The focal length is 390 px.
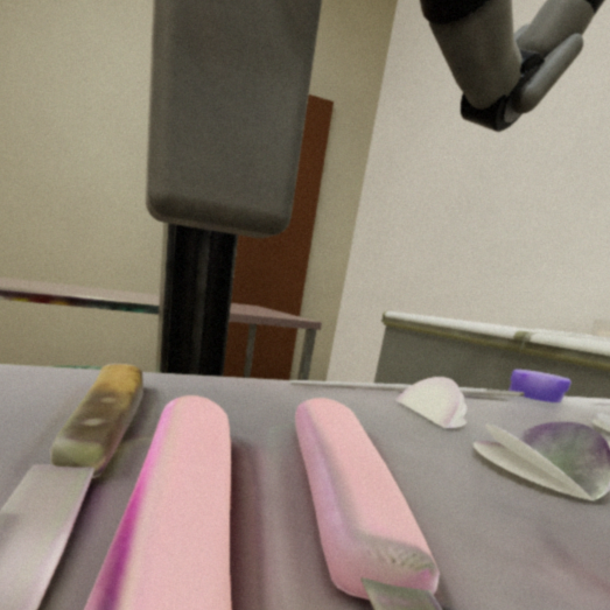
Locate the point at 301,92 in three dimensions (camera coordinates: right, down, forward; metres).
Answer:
(-0.014, -0.203, 0.506)

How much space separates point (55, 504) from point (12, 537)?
0.042 ft

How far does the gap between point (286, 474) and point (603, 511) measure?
0.363 ft

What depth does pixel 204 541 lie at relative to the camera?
57mm

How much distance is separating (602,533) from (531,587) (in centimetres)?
5.1

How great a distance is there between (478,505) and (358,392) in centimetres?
14.5

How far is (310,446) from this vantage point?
0.117m

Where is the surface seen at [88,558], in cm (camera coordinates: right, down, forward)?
(-4.5, 5.3, 6.4)

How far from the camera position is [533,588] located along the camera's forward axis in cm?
8.4

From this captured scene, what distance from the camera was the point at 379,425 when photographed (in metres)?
0.197

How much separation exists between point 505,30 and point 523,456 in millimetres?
564

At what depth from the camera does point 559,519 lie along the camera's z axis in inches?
4.86

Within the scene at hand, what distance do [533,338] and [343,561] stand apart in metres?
1.173

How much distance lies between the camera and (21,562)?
55 mm

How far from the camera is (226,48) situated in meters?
0.469

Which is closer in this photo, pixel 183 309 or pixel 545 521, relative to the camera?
pixel 545 521

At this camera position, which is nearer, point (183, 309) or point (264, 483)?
point (264, 483)

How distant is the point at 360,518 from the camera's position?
0.076 m

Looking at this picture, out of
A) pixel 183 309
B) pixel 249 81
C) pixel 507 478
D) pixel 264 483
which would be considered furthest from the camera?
pixel 183 309

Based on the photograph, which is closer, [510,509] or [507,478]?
[510,509]

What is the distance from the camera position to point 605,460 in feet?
0.496

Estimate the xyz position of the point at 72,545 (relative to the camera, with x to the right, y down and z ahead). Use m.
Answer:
(-0.050, 0.052, 0.067)

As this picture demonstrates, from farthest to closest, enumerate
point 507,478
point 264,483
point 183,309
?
point 183,309, point 507,478, point 264,483
